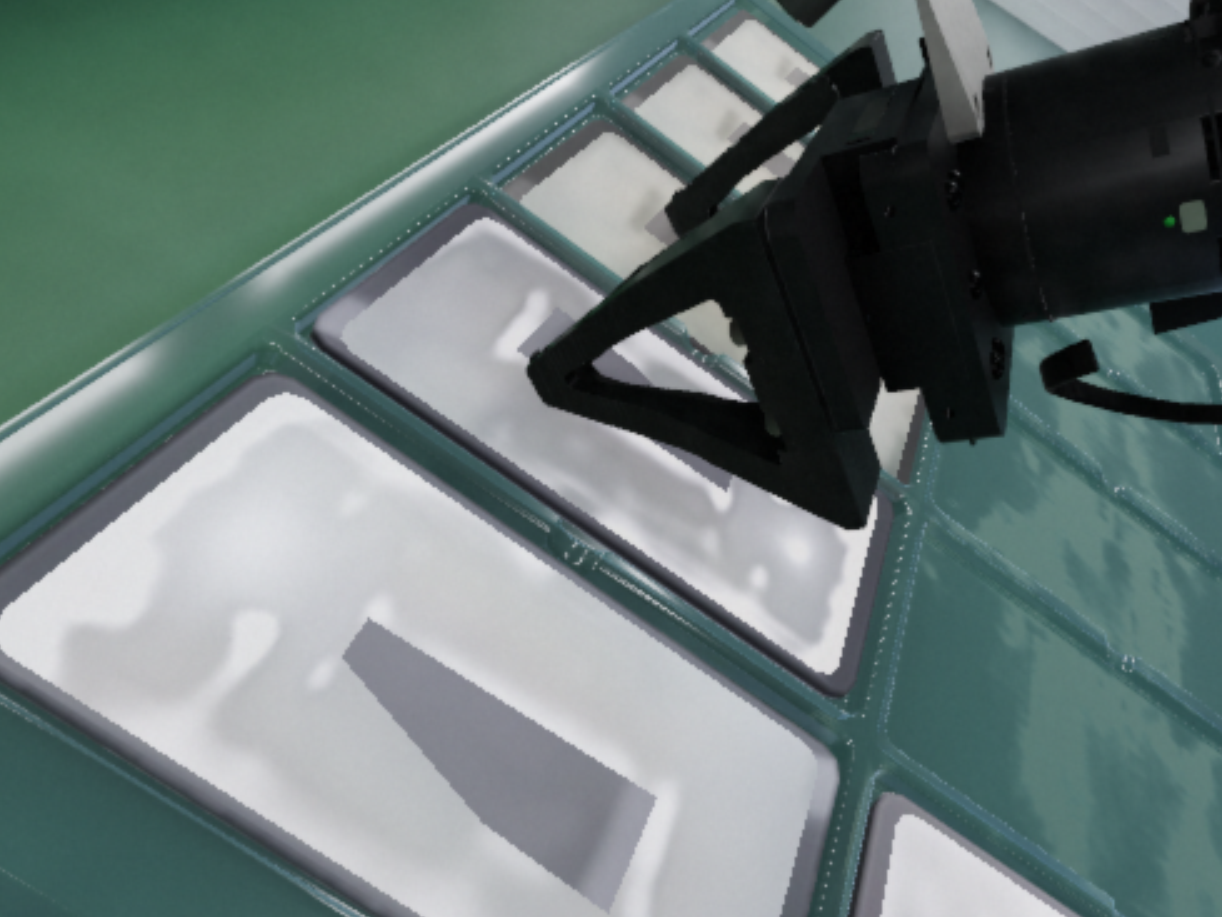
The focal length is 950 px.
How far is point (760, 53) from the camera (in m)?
0.505
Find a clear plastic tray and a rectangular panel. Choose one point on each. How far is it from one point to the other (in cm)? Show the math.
Clear plastic tray: at (1053, 585), depth ≈ 35.1 cm
Rectangular panel: at (630, 765), depth ≈ 21.1 cm
Difference in the image plane ≈ 14.0 cm
Depth difference = 35.1 − 21.1 = 14.0 cm
Straight-line distance = √(difference in the image plane² + depth difference²) = √(14.0² + 14.0²) = 19.8 cm
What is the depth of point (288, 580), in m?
0.195
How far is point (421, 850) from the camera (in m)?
0.177
